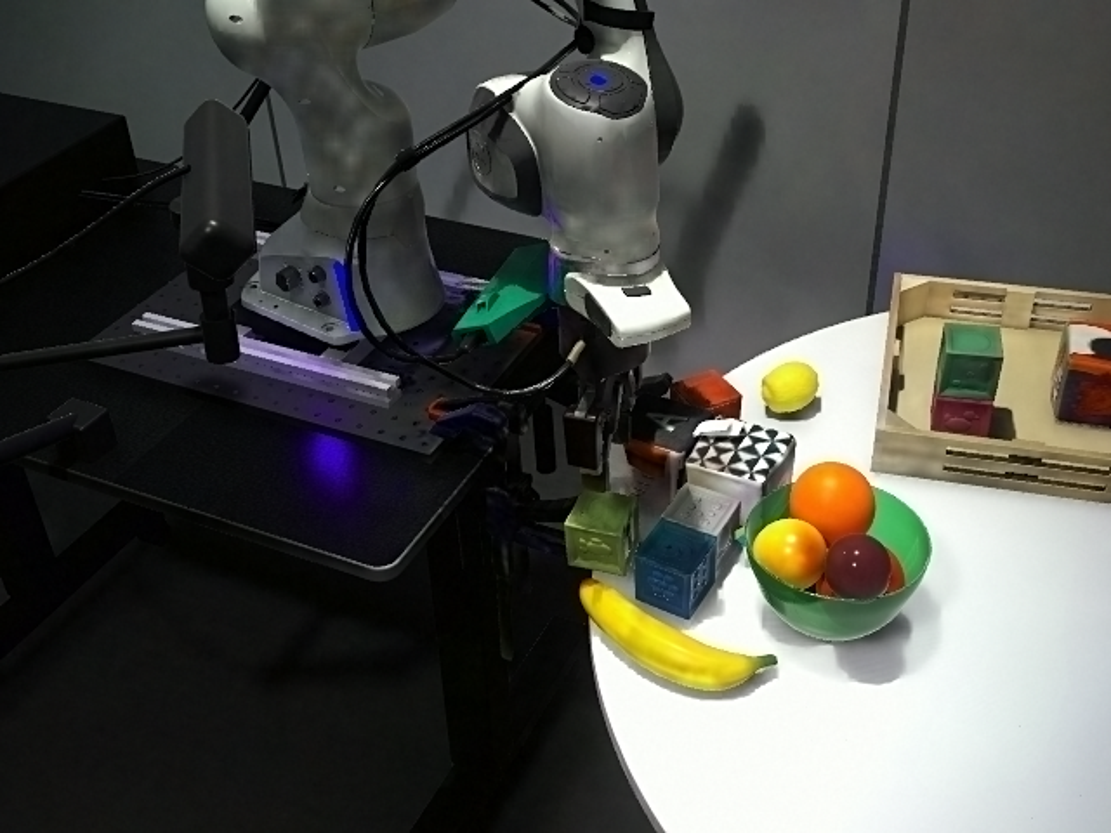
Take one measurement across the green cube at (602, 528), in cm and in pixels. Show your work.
Real size ≈ 7.3 cm
Endpoints: (594, 570), (610, 491)
Size in pixels = √((610 - 594)² + (570 - 491)²) = 81 px
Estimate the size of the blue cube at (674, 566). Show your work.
Real size ≈ 7.5 cm
Endpoints: (658, 608), (689, 529)
Size in pixels = √((689 - 658)² + (608 - 529)²) = 85 px
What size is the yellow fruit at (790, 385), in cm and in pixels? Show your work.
Real size ≈ 5.9 cm
Endpoints: (762, 396), (817, 377)
Size in pixels = √((817 - 762)² + (396 - 377)²) = 58 px
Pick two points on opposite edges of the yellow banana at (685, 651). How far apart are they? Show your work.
Real size ≈ 15.3 cm
Endpoints: (583, 608), (747, 678)
Size in pixels = √((747 - 583)² + (678 - 608)²) = 178 px
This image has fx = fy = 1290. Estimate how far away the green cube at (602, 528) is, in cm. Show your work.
Depth = focal length · real size / size in pixels = 1290 · 7.3 / 81 = 116.3 cm
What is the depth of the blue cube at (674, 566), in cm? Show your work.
Depth = focal length · real size / size in pixels = 1290 · 7.5 / 85 = 113.8 cm
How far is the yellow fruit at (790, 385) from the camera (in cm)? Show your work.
Depth = focal length · real size / size in pixels = 1290 · 5.9 / 58 = 131.2 cm
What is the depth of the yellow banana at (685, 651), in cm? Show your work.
Depth = focal length · real size / size in pixels = 1290 · 15.3 / 178 = 110.9 cm
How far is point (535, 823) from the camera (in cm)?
182.0
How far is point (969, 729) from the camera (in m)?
1.011
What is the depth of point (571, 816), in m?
1.826
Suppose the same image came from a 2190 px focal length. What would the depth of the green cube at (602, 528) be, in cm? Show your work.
Depth = focal length · real size / size in pixels = 2190 · 7.3 / 81 = 197.4 cm
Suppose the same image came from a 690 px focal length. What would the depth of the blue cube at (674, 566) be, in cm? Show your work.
Depth = focal length · real size / size in pixels = 690 · 7.5 / 85 = 60.9 cm
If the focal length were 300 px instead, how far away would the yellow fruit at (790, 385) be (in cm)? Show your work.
Depth = focal length · real size / size in pixels = 300 · 5.9 / 58 = 30.5 cm
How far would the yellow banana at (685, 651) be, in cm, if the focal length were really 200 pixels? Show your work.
Depth = focal length · real size / size in pixels = 200 · 15.3 / 178 = 17.2 cm
